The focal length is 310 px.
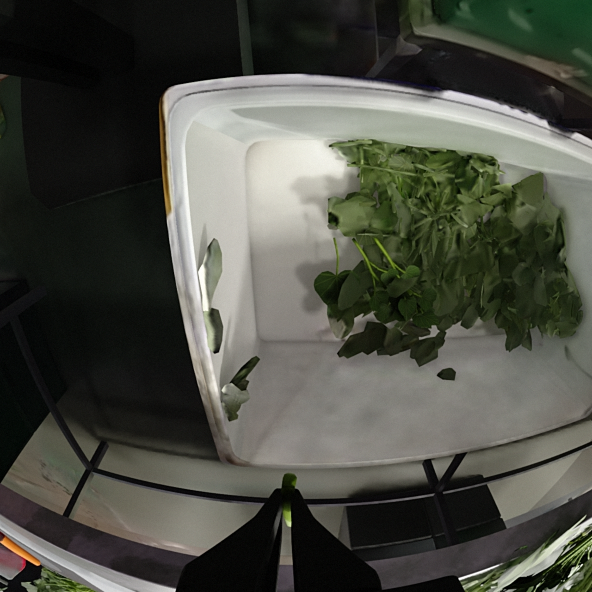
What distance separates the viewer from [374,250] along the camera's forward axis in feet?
1.564

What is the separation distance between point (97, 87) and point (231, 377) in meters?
0.675

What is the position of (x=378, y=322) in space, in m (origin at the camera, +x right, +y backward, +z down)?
(0.155, -0.560, 0.050)

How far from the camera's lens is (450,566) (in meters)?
0.185

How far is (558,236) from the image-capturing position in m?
0.433

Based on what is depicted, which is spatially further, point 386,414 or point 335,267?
point 335,267

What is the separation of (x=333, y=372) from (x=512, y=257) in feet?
1.243

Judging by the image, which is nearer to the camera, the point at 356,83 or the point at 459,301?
the point at 356,83

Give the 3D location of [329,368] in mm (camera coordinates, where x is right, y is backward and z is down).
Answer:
(59, -527, 128)

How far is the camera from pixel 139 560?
7.29 inches

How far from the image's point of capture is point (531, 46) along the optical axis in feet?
0.728

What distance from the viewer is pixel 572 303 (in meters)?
0.398

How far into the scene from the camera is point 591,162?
0.619ft

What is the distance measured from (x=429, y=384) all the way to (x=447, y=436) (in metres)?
0.118

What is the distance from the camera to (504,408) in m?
0.398

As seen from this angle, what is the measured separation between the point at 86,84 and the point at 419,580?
965mm

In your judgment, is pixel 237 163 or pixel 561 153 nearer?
pixel 561 153
